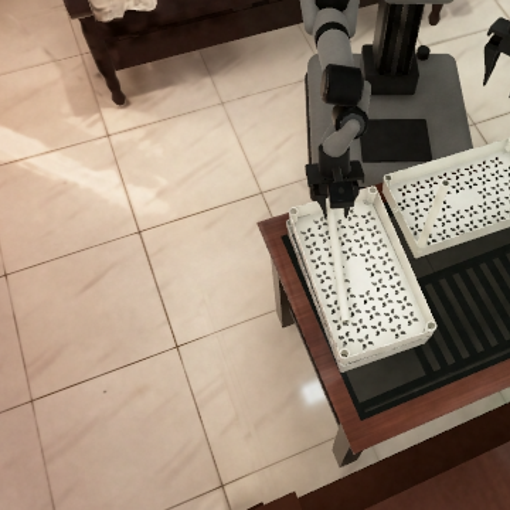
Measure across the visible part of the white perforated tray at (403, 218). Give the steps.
True size ≈ 19.9 cm
Edges: (454, 154), (482, 236)
Size in pixels = √((482 - 454)² + (236 - 154)²) = 87 px
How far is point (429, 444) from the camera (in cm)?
119.8
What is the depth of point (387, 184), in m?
1.243
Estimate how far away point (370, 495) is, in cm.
114.8
